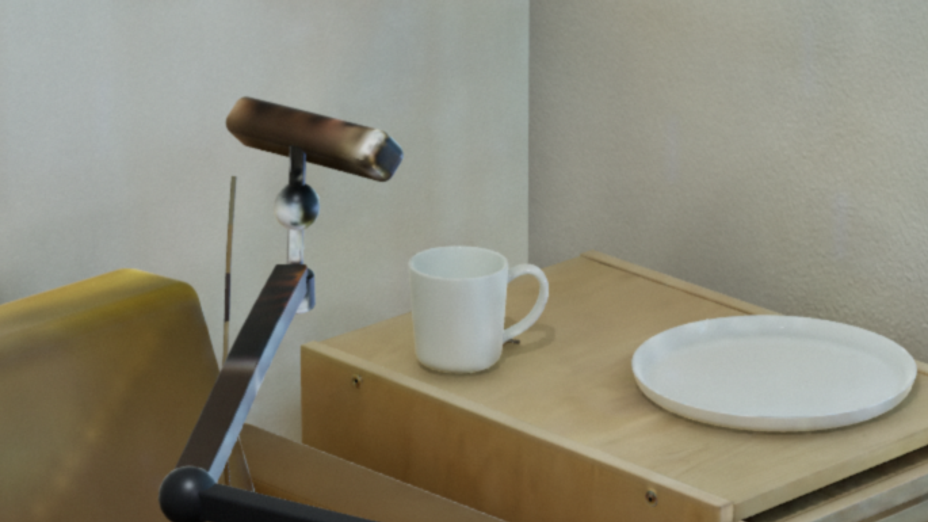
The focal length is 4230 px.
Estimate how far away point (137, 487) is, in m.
3.698
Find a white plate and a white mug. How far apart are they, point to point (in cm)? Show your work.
White plate: at (871, 374), depth: about 393.7 cm
White mug: at (449, 309), depth: about 389.2 cm
Offset across the image: about 39.6 cm
Depth offset = 393.7 - 389.2 = 4.5 cm
Distance = sqrt(offset across the image^2 + depth offset^2) = sqrt(39.6^2 + 4.5^2) = 39.9 cm
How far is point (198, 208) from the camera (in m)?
4.109
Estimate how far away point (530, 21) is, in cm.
438.0
